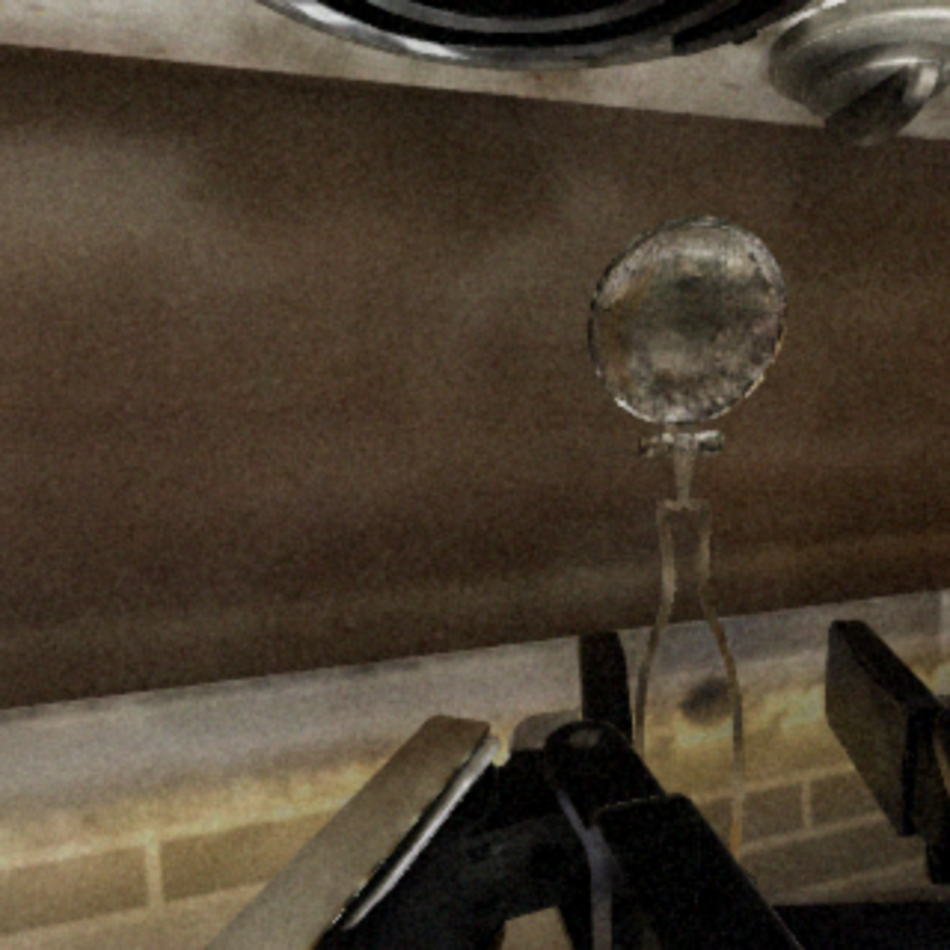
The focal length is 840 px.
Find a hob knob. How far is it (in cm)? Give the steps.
Pixel: (859, 81)
Edges: (864, 47), (903, 127)
Size in the image = sqrt((903 - 864)^2 + (127 - 47)^2) = 89 px
Physical size ≈ 2.2 cm
Distance = focal length * physical size / size in the image = 840 * 2.2 / 89 = 20.8 cm
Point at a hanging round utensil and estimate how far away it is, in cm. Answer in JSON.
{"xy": [660, 304], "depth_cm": 18.4}
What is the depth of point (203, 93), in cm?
20.4
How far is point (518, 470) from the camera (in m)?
0.233
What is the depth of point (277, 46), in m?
0.196
